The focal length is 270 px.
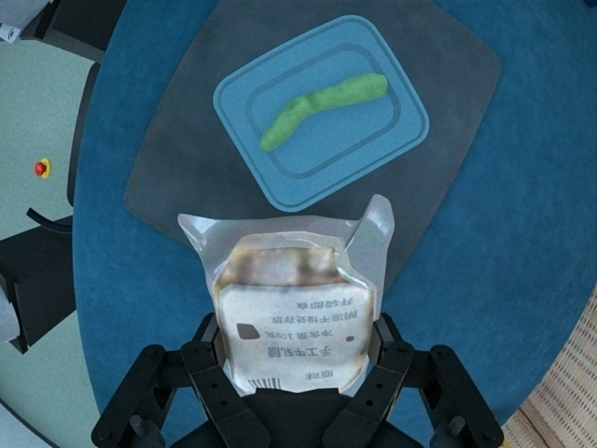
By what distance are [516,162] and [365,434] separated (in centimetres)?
26.5

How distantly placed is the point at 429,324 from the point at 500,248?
106 millimetres

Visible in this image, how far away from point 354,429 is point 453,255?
20.5 cm

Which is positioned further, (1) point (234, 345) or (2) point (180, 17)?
(2) point (180, 17)

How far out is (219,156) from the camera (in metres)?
0.20

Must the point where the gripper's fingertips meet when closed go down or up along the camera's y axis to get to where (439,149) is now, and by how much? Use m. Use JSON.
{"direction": "up", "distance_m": 0.116}

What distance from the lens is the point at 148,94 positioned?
0.618 feet

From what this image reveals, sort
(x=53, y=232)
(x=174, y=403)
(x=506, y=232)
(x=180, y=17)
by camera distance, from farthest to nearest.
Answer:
(x=53, y=232)
(x=174, y=403)
(x=506, y=232)
(x=180, y=17)

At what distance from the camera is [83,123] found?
27.96 inches

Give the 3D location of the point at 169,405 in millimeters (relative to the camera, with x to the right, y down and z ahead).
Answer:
(-58, 82, 94)

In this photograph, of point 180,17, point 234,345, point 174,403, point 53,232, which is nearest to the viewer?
point 234,345

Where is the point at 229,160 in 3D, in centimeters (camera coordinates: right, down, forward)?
(-5.3, -4.9, 20.0)

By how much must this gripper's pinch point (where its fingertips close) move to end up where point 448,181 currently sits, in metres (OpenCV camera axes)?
(0.126, -0.091, 0.047)

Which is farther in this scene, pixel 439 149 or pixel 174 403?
pixel 174 403

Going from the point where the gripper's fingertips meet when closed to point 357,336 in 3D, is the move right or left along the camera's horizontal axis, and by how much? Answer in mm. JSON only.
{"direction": "right", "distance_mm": 30}

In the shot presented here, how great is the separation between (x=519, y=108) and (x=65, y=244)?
0.72 m

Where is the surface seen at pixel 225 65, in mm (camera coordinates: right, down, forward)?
(-57, -124, 182)

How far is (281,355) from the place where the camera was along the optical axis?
0.12m

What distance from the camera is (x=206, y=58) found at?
18.0 centimetres

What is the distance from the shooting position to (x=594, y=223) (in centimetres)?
21.0

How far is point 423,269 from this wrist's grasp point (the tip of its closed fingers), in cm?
13.3

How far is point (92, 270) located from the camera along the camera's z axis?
0.747ft

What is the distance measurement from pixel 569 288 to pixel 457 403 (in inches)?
14.12

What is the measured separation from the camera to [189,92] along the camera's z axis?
7.34 inches

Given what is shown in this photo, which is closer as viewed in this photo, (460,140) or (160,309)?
(460,140)

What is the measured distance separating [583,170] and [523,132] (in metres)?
0.13

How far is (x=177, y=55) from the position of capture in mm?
180
